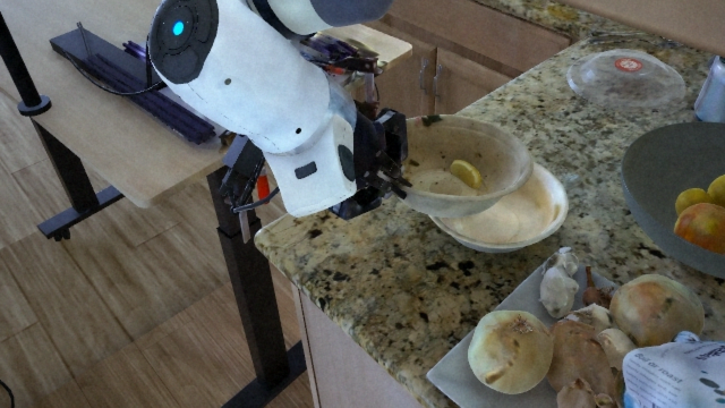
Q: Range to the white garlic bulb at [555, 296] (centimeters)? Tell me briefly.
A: 73.8 cm.
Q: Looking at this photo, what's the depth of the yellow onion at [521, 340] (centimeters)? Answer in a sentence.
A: It's 62.7 cm away.
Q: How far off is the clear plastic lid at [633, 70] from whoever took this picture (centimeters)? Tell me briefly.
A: Roughly 112.7 cm.
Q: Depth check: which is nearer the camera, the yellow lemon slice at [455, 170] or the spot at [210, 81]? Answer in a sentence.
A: The nearer one is the spot at [210, 81].
